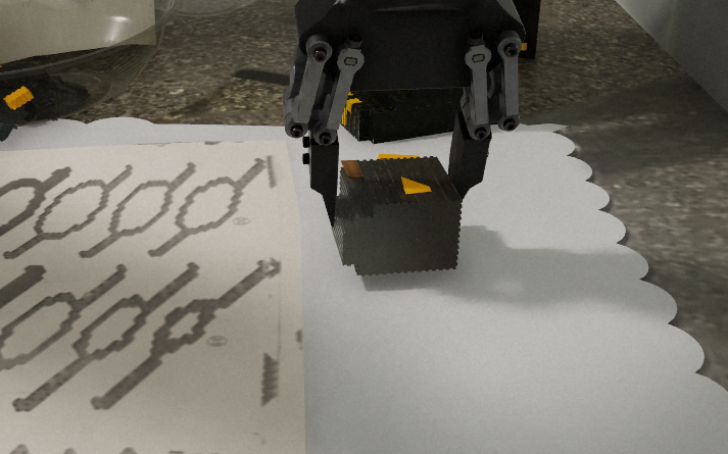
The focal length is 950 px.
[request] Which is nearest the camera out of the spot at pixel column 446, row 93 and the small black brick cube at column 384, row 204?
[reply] The small black brick cube at column 384, row 204
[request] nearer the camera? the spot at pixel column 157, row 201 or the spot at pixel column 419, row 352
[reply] The spot at pixel column 419, row 352
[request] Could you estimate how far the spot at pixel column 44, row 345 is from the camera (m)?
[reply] Approximately 0.406 m
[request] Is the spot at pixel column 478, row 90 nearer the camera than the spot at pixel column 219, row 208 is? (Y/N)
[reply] Y
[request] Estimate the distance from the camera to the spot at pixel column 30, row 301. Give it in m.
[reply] Approximately 0.435 m
